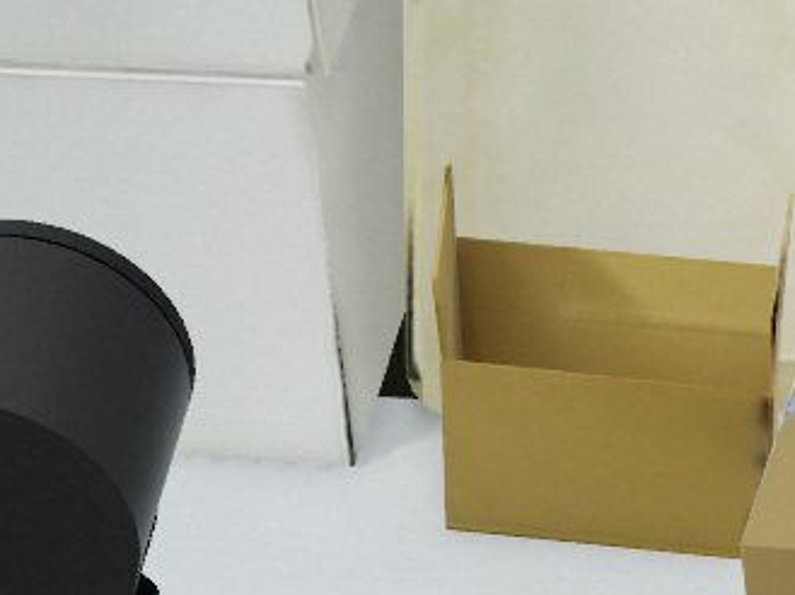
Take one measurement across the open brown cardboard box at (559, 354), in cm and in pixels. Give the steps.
True size: about 15.4 cm
Edges: (440, 343), (778, 377)
Apparent size = sqrt((778 - 440)^2 + (377 - 343)^2) = 340 px
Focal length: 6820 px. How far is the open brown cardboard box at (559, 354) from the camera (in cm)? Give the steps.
Distance = focal length * true size / apparent size = 6820 * 15.4 / 340 = 308.9 cm
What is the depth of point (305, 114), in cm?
302.0
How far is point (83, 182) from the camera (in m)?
3.062
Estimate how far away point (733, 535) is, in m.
3.057
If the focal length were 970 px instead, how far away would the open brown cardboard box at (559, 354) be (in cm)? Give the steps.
Distance = focal length * true size / apparent size = 970 * 15.4 / 340 = 43.9 cm
